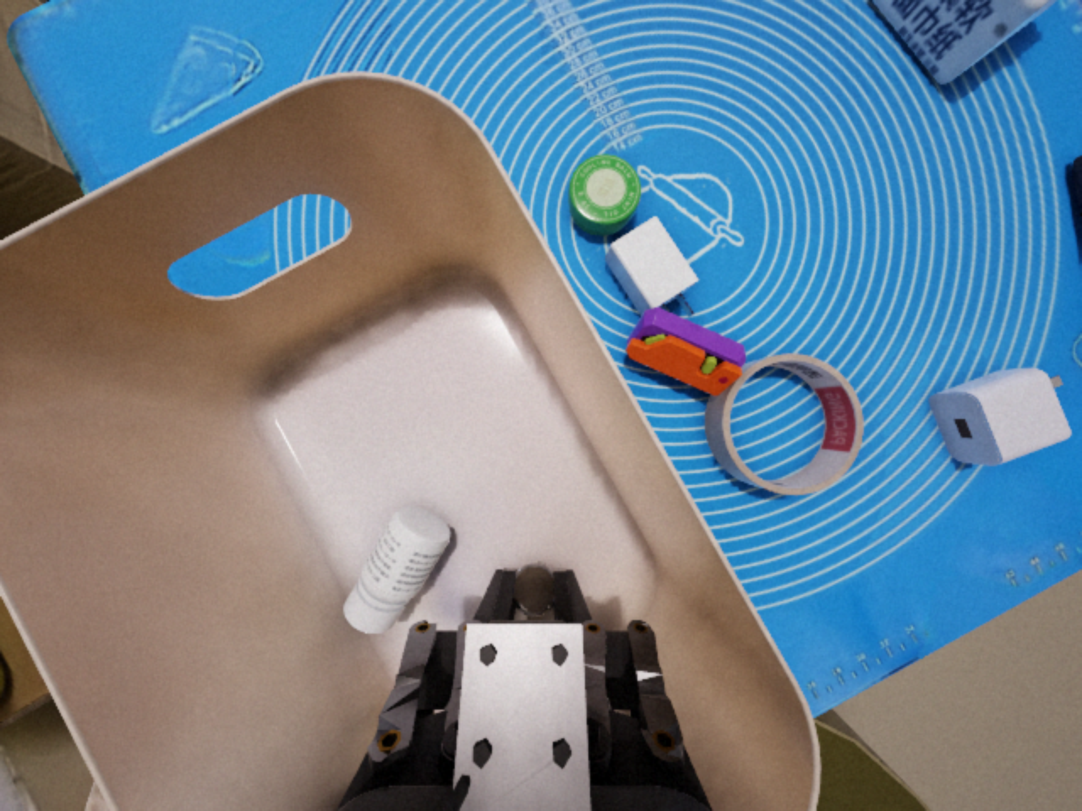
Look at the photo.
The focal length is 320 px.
the white pill bottle at column 425, row 534 measured width: 34 mm
the tape roll distance from lens: 203 mm
